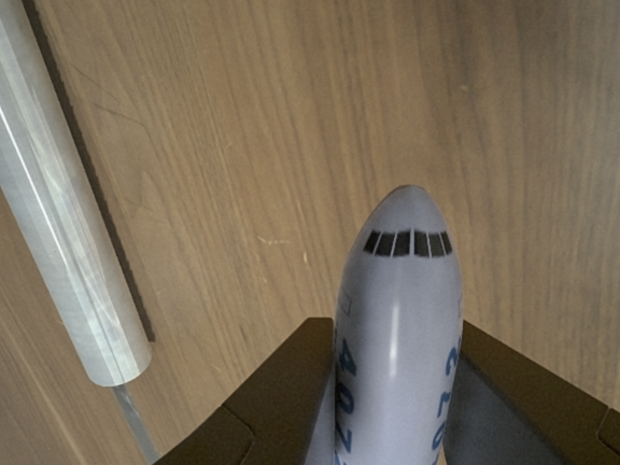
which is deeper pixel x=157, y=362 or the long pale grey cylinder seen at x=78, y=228 Pixel x=157, y=362.
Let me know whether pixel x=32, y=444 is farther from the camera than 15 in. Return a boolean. True
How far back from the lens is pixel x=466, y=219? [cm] About 30.6 cm.
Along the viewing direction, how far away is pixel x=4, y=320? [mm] About 541 mm.
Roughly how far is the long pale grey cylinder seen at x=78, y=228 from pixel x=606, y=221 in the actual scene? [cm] About 27.1 cm.
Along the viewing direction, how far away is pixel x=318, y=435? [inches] About 2.9 in.
